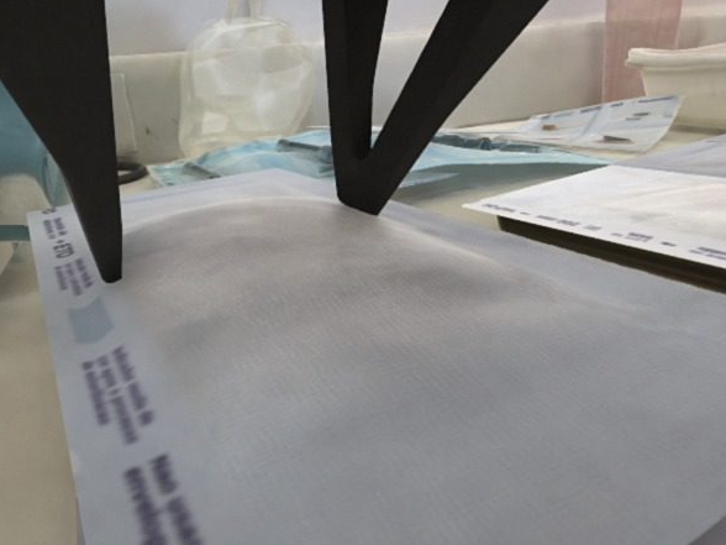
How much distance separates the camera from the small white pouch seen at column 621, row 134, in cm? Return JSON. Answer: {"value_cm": 45.4}
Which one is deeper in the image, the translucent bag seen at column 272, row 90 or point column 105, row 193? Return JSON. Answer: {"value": "translucent bag seen at column 272, row 90"}
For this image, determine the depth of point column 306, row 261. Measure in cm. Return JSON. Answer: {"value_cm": 9.6}
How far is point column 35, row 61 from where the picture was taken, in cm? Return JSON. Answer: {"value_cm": 5.7}
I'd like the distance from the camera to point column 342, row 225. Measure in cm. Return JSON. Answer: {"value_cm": 11.5}
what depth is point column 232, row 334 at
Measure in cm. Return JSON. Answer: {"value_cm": 7.8}
